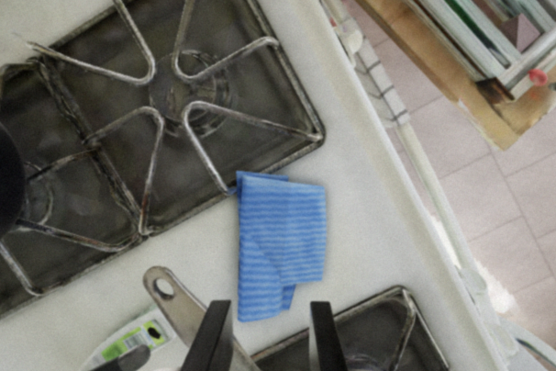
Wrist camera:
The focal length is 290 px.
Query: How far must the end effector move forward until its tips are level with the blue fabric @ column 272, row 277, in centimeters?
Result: Roughly 18.3 cm.
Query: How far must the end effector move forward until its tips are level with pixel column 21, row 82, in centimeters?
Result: Roughly 21.2 cm.
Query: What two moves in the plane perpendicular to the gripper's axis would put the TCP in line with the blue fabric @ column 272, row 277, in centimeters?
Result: The in-plane displacement from the gripper axis to the blue fabric @ column 272, row 277 amounts to 0.7 cm to the left and 8.4 cm down.
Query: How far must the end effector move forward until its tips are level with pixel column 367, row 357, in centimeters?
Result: Roughly 21.1 cm.
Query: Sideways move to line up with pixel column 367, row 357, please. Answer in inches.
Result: 4.0 in to the right to line up with pixel column 367, row 357.
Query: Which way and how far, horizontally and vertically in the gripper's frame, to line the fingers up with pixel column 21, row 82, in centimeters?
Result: The sideways and vertical offset from the gripper's axis to pixel column 21, row 82 is 27.0 cm to the left and 11.6 cm up.
